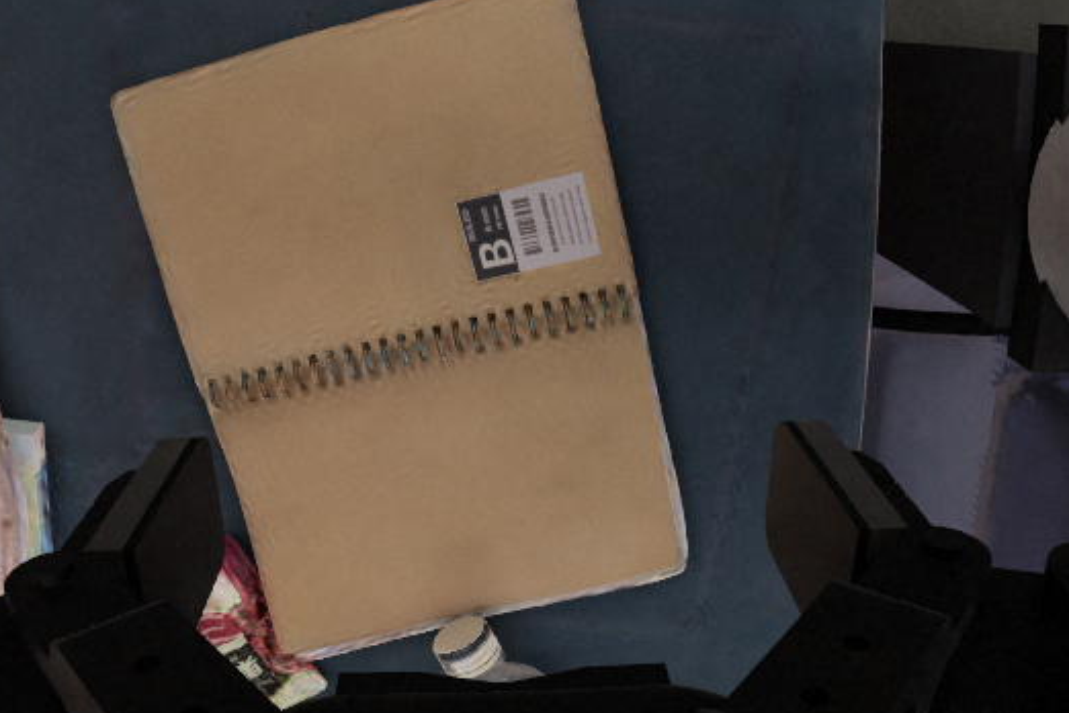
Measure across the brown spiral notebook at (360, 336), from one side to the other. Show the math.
True size ≈ 21.1 cm
Edges: (194, 380), (632, 267)
Apparent size = sqrt((632 - 194)^2 + (380 - 267)^2) = 452 px
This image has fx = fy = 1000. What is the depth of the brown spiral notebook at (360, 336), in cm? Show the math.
Distance = focal length * true size / apparent size = 1000 * 21.1 / 452 = 46.7 cm
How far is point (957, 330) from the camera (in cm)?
63.8
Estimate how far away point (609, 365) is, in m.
0.458
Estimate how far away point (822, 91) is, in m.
0.421
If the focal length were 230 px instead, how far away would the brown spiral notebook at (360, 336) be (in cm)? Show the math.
Distance = focal length * true size / apparent size = 230 * 21.1 / 452 = 10.7 cm
